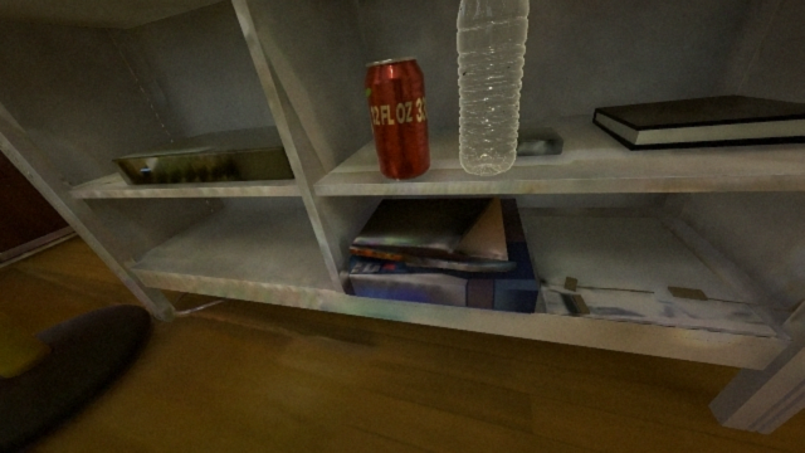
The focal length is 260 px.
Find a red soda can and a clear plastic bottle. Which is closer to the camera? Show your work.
Red soda can: pixel (394, 146), depth ≈ 28.5 cm
Clear plastic bottle: pixel (482, 102), depth ≈ 24.5 cm
Compare the depths: 24.5 < 28.5
Closer: clear plastic bottle
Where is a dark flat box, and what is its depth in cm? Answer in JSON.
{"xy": [169, 165], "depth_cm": 41.8}
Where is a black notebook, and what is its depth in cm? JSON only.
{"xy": [733, 116], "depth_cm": 26.8}
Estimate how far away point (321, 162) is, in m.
0.366
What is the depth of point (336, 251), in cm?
40.9
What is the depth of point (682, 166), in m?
0.249
